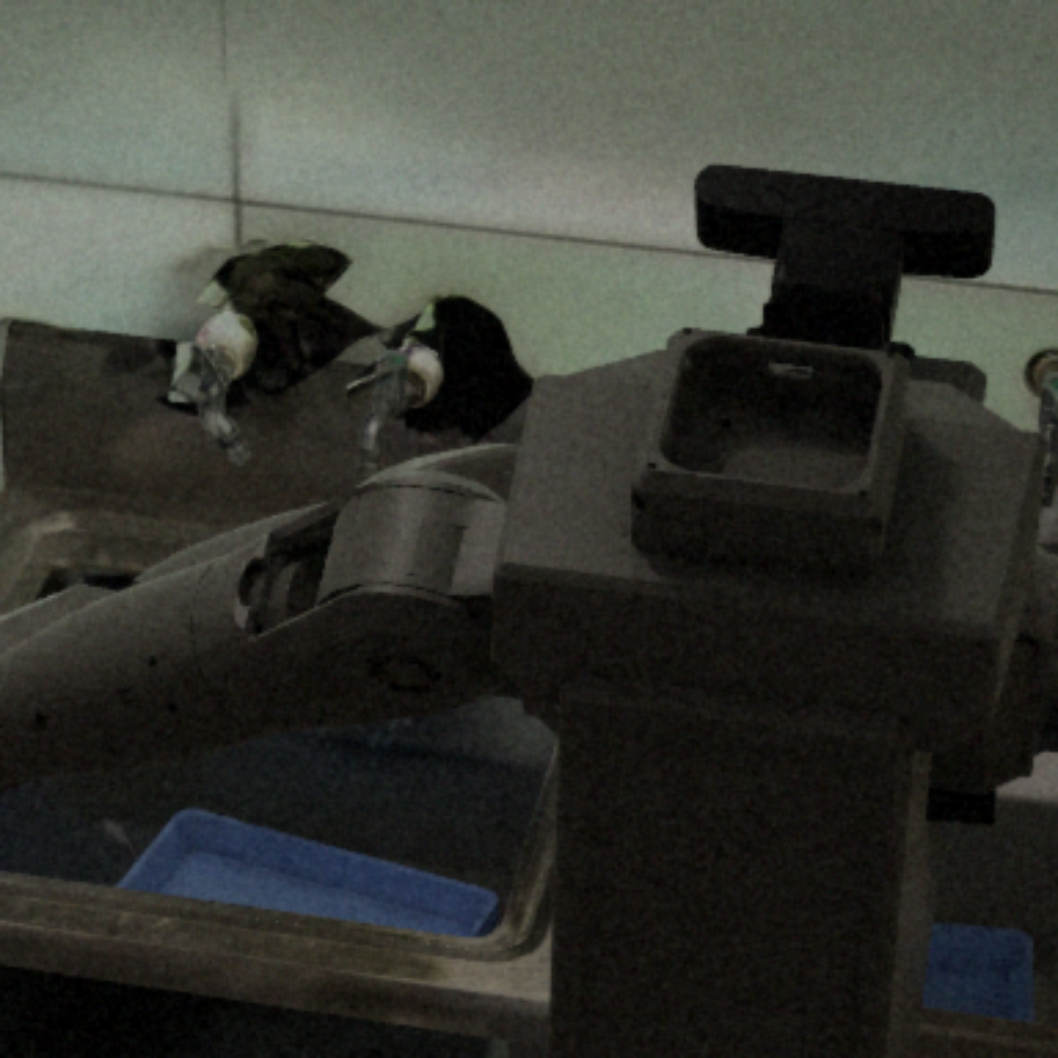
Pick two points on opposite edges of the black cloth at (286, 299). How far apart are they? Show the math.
Actual size ≈ 10.6 cm
Edges: (260, 251), (324, 366)
Size in the image = √((324 − 260)² + (366 − 251)²) = 132 px
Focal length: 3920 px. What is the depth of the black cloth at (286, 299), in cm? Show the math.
Depth = focal length × actual size / size in the image = 3920 × 10.6 / 132 = 314.8 cm
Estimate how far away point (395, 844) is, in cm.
325.2
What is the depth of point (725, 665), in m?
2.001
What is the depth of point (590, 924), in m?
2.100
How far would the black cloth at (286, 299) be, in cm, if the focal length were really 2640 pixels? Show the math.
Depth = focal length × actual size / size in the image = 2640 × 10.6 / 132 = 212.0 cm
